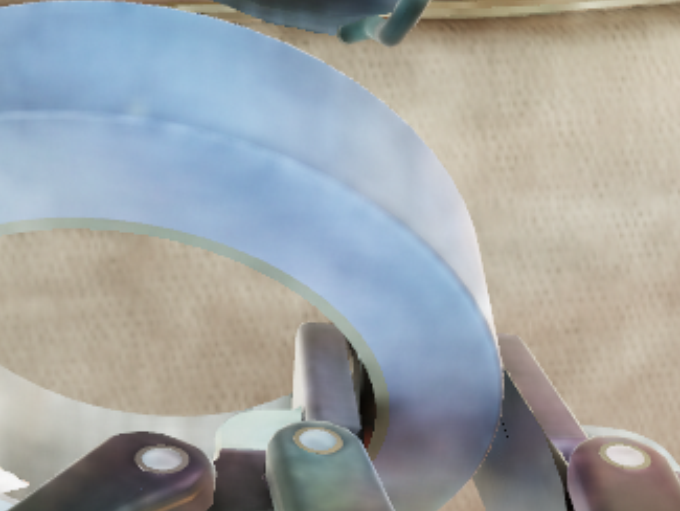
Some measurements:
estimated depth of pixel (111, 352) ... 0.270 meters
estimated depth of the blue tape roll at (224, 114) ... 0.118 meters
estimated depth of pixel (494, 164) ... 0.291 meters
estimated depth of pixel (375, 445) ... 0.158 meters
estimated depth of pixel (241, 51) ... 0.128 meters
